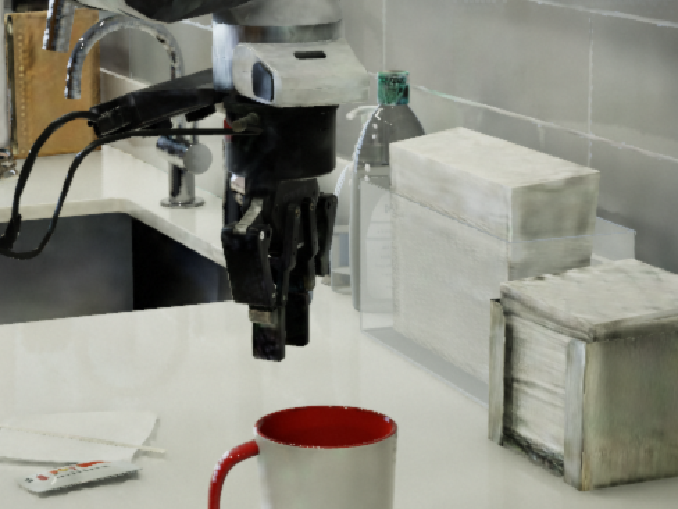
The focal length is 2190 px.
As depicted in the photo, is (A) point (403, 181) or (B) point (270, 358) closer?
(B) point (270, 358)

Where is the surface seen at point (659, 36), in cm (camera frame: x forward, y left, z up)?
(176.7, -25.5, 17.4)

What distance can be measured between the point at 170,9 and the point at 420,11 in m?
0.81

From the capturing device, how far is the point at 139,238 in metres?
2.67

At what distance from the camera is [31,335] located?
6.639ft

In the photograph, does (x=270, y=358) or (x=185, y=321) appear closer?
(x=270, y=358)

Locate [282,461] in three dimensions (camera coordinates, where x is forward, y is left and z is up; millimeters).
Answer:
(1319, 34, -124)

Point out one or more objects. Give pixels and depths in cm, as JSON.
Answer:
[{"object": "napkin holder", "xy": [639, 408], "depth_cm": 159.7}]

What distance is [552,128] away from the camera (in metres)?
1.94

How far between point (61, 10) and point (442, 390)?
27.50 inches

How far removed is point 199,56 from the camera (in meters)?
2.72

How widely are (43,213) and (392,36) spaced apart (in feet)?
2.04

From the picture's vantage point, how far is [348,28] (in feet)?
7.58

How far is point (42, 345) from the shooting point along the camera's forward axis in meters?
1.99

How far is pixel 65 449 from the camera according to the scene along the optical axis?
1671 mm

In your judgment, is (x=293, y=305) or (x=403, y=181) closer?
(x=293, y=305)

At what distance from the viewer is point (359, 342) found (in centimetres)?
199.9

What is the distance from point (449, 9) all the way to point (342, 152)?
30.3 cm
